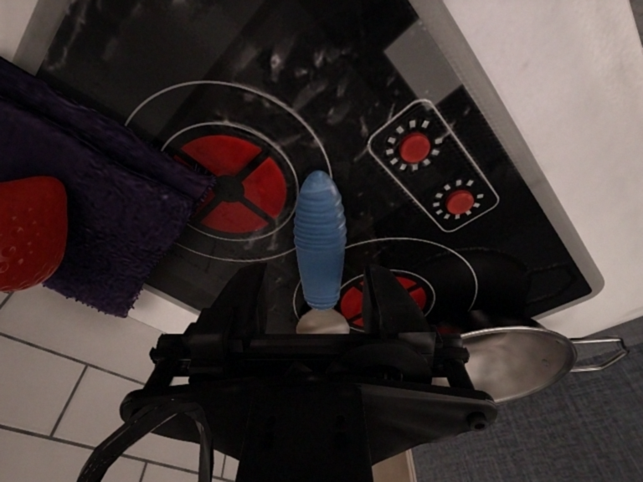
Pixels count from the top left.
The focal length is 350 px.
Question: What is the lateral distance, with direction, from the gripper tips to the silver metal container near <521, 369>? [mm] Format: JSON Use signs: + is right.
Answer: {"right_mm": 137}

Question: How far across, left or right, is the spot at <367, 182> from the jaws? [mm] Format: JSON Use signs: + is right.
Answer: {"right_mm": 23}

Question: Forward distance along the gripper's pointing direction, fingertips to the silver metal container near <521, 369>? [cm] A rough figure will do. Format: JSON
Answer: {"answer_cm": 4}

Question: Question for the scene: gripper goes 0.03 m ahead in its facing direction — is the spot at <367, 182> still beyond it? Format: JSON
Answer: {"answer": false}

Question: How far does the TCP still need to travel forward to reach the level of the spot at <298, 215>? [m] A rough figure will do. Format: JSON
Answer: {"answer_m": 0.01}

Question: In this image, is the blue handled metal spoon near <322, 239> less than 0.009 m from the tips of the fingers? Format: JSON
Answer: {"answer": false}

